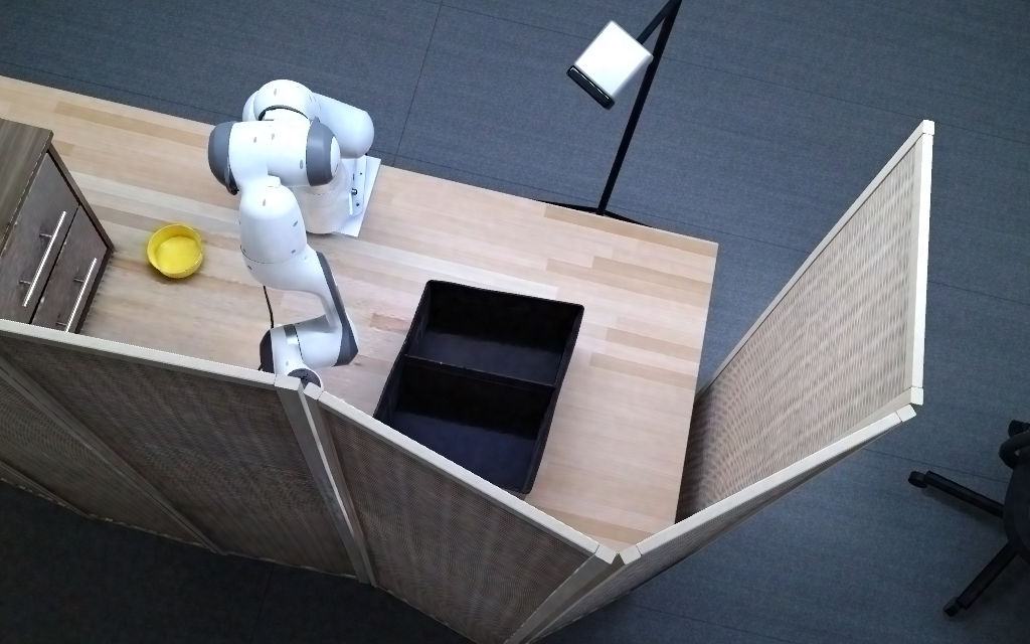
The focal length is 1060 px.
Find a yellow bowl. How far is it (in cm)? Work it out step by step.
Location: (179, 249)
Endpoints: (146, 251), (202, 251)
Size in pixels = 202 - 146 = 56 px
Actual size: about 11.7 cm
Distance from the camera = focal length * actual size / size in pixels = 1060 * 11.7 / 56 = 221.5 cm
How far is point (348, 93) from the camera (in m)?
3.427
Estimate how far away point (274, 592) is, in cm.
285.9
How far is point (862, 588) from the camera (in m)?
3.002
